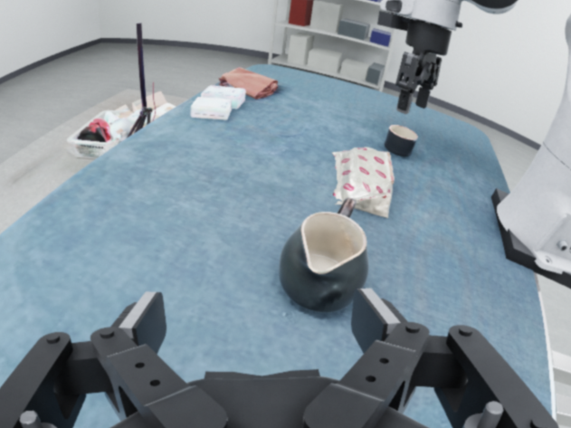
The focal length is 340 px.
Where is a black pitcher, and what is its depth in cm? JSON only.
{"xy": [318, 252], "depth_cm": 36.8}
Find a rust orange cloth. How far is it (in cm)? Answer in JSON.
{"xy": [259, 81], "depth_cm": 72.4}
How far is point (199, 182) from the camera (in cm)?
45.7
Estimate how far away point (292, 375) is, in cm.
8.5
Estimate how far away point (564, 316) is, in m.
1.214
